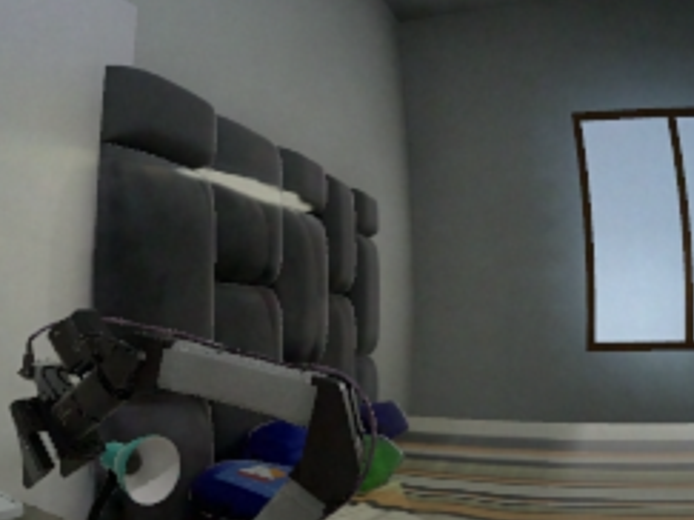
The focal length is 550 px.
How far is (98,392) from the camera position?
1.894 ft

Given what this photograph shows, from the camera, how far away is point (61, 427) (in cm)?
59.1

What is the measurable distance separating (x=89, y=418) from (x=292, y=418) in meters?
0.258

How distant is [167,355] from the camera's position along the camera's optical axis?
57.2 centimetres

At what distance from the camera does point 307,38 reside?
198.0 cm

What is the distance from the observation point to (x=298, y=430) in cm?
132.2

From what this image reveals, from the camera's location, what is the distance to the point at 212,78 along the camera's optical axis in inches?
54.63

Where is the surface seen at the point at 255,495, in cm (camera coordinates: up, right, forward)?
(-48.1, -17.3, 103.4)

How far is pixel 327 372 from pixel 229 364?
109mm

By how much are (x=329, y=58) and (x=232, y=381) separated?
6.155 feet

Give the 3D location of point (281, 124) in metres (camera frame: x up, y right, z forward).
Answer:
(0.442, -0.203, 1.738)

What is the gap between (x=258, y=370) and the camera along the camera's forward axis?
1.864 feet

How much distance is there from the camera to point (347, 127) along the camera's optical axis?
2294 mm

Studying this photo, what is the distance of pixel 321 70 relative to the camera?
2.082m

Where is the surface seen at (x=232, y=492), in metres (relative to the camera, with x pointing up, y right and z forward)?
(-0.478, -0.220, 1.033)
